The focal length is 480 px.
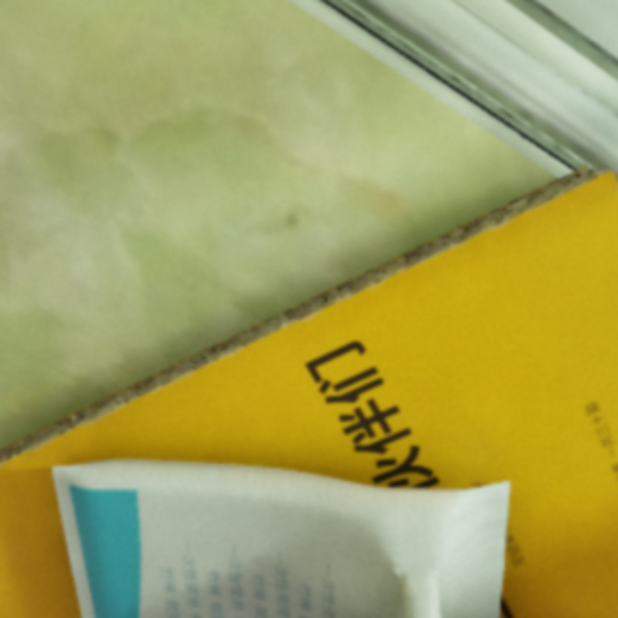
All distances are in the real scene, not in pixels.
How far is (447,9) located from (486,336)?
0.073 meters

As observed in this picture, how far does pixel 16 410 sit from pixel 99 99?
0.290 feet

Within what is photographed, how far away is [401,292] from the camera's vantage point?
10.4 centimetres

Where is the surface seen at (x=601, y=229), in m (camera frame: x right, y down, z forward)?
(0.062, -0.018, 0.092)

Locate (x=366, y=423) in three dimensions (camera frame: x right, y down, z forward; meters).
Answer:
(0.015, 0.026, 0.117)

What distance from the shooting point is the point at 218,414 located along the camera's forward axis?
122mm

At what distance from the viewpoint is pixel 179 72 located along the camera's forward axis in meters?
0.106

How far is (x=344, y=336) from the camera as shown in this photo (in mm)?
110

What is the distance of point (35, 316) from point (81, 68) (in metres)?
0.064

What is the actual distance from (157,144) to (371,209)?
0.052 m

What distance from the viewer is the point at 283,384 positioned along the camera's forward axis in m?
0.117

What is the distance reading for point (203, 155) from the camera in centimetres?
11.2

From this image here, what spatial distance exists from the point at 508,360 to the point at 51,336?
116 millimetres

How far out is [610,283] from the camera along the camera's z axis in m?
0.096

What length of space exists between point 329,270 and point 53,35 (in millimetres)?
81

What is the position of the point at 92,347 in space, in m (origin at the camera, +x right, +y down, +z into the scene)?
(-0.055, 0.008, 0.136)

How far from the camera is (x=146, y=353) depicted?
0.441 feet

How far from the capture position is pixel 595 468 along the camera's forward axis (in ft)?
0.371
